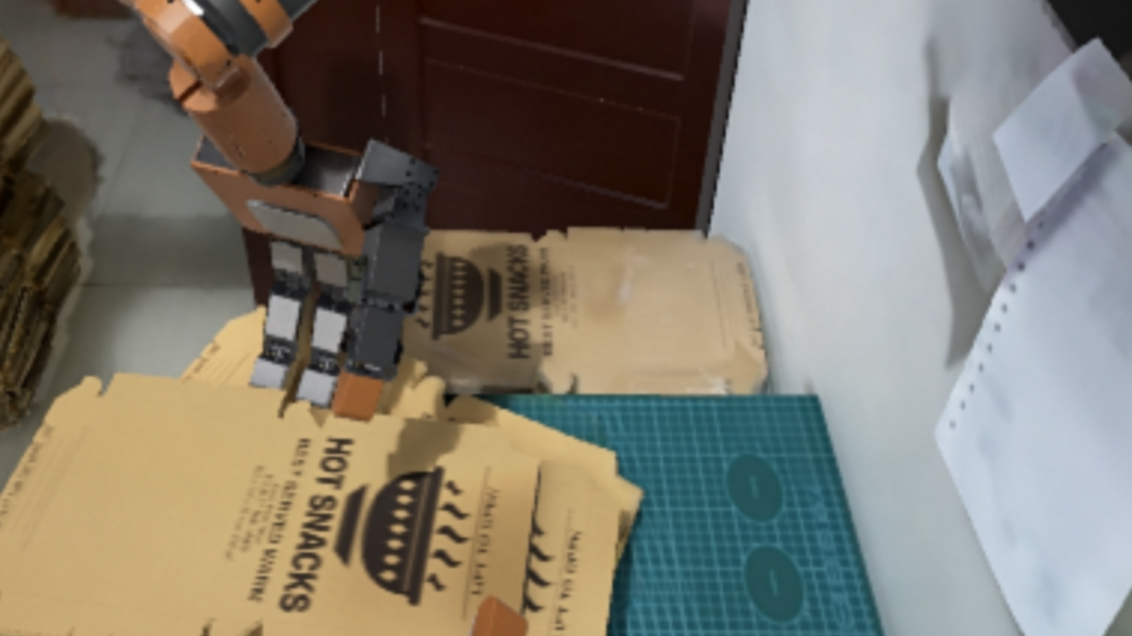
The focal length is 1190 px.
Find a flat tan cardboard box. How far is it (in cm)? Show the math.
Position in the image: (273, 518)
Edges: (0, 494), (525, 559)
Span in pixels = √((525 − 0)² + (559 − 494)²) = 529 px
True span ≈ 38.5 cm
Depth = focal length × true span / span in pixels = 1190 × 38.5 / 529 = 86.6 cm
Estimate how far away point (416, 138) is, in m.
1.66
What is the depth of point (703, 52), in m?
1.39
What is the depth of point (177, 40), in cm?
61.4
